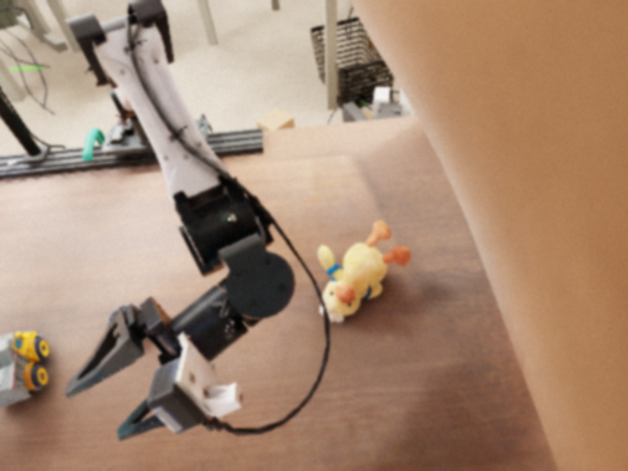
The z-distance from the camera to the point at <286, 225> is 0.729 meters.
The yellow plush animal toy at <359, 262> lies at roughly 0.591 meters from the camera.
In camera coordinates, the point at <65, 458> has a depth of 0.528 meters.
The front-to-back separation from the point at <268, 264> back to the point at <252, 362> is 0.234 meters.
